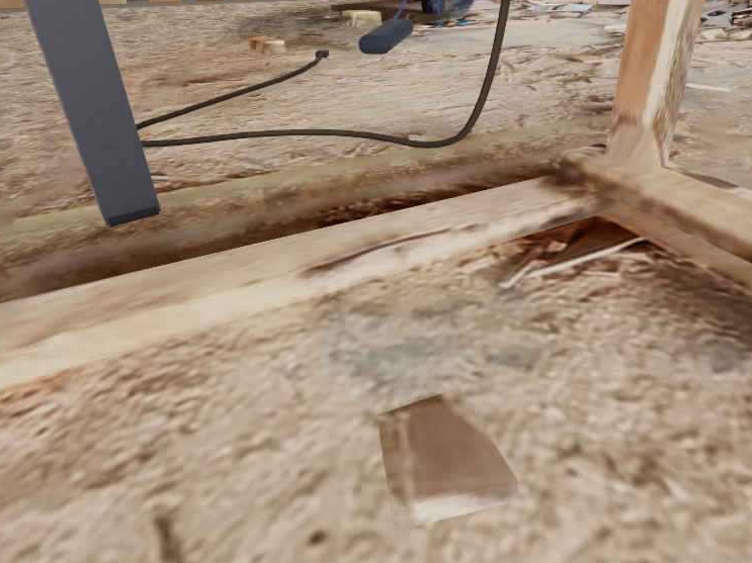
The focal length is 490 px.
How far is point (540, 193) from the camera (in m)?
0.41
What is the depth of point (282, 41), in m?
1.25
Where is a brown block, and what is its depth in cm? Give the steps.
Location: (454, 456)
Edge pixels: (430, 397), (458, 515)
Size in pixels = √((458 − 430)² + (515 − 397)²) = 121 px
Actual size ≈ 5.0 cm
Depth = focal length × actual size / size in pixels = 490 × 5.0 / 121 = 20.2 cm
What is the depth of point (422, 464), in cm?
19.6
